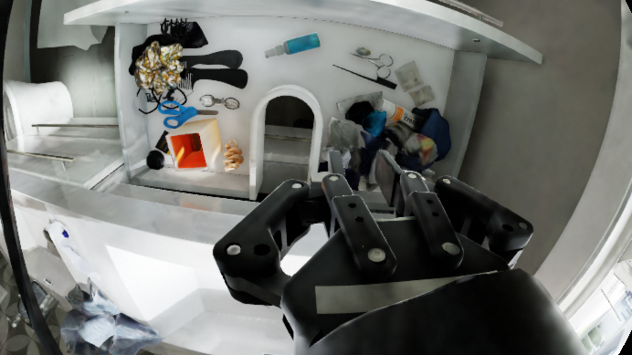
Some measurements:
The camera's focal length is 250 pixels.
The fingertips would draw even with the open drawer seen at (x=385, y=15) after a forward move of 19.3 cm.
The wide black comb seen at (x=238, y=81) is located 34.8 cm from the end effector's fingertips.
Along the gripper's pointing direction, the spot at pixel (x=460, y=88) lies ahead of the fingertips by 28.7 cm.
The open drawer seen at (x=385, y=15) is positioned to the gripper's right.
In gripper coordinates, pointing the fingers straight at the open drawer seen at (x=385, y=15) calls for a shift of 7.2 cm to the right and 13.2 cm up.
